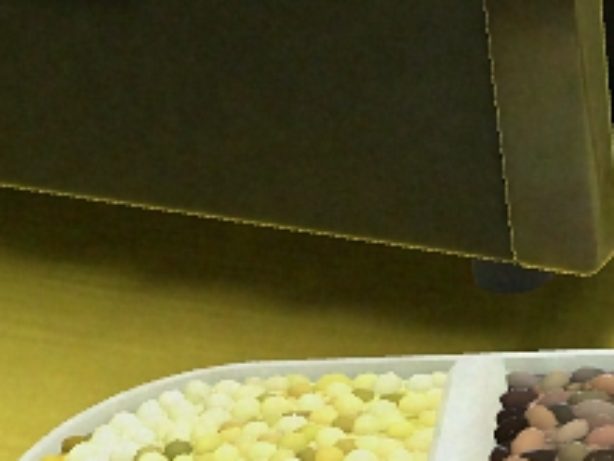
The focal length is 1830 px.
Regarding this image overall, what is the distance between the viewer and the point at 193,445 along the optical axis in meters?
0.33

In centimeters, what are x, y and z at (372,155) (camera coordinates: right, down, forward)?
(1.4, -1.5, 37.8)

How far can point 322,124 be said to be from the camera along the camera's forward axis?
381 mm

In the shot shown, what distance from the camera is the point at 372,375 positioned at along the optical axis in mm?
348

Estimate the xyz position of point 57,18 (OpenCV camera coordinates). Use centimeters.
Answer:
(-5.5, -4.7, 40.8)

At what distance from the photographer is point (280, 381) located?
35.0 cm

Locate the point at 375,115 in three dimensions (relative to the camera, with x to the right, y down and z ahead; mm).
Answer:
(14, -23, 372)

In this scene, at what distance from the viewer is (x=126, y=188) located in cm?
42.2

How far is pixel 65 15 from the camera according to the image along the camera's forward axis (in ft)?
1.33

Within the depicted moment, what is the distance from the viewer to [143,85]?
0.40 m

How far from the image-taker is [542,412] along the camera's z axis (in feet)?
1.06

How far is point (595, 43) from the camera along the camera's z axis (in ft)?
1.14
